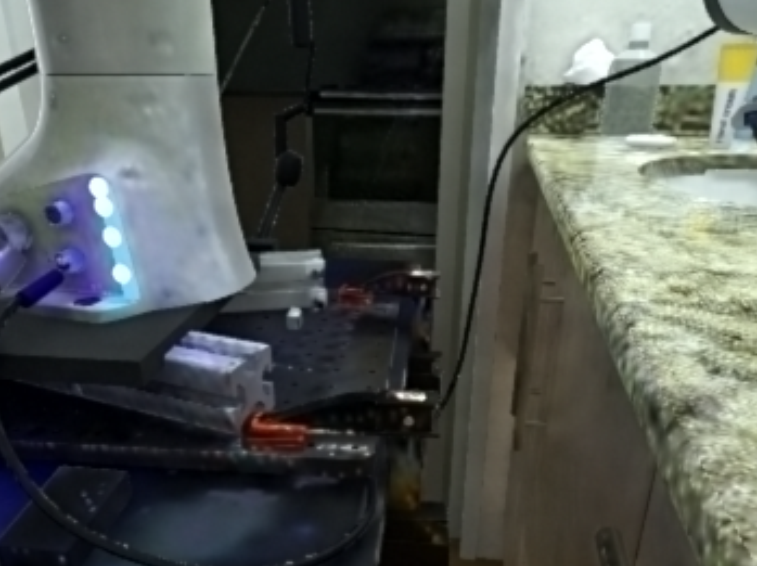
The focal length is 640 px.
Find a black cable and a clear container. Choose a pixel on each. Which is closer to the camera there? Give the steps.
Black cable: pixel (42, 497), depth: about 28.0 cm
Clear container: pixel (627, 103), depth: about 96.0 cm
Depths: 28.0 < 96.0
Answer: black cable
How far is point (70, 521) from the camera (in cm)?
27.3
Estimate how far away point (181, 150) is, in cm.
40.3
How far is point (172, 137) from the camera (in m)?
0.40
